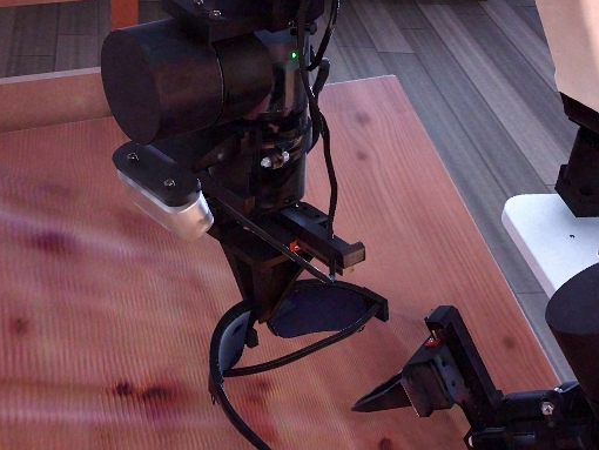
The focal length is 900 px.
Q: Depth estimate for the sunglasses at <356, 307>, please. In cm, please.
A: roughly 62.5 cm
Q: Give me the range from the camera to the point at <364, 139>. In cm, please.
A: roughly 103.2 cm
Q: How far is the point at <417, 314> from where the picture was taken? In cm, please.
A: roughly 79.0 cm
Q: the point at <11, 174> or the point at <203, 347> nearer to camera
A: the point at <203, 347>
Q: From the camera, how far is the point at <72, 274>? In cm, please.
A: roughly 78.5 cm
